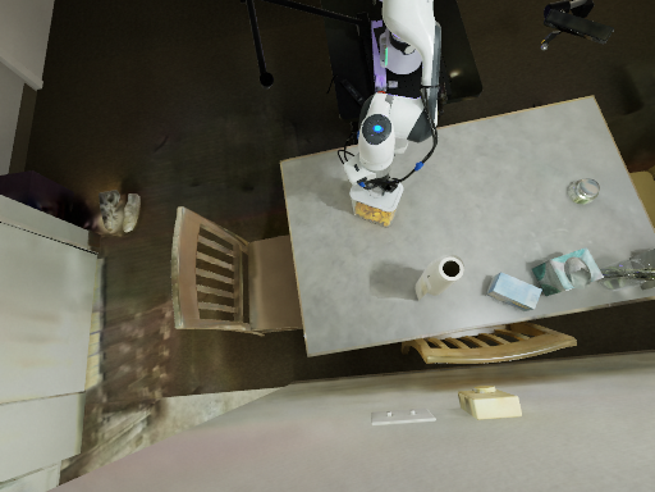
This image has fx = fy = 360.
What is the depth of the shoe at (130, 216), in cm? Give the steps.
Real size ≈ 24.8 cm
Endpoints: (129, 231), (133, 193)
Size in pixels = √((133 - 129)² + (231 - 193)²) = 38 px
Distance from the camera = focal length · real size / size in pixels = 360 · 24.8 / 38 = 234.9 cm
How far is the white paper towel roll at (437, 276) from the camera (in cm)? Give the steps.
Real size ≈ 8.3 cm
Endpoints: (428, 265), (446, 288)
Size in pixels = √((446 - 428)² + (288 - 265)²) = 29 px
Distance from the camera = focal length · real size / size in pixels = 360 · 8.3 / 29 = 103.0 cm
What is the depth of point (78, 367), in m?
2.004
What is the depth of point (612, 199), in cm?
123.0
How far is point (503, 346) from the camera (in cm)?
108.7
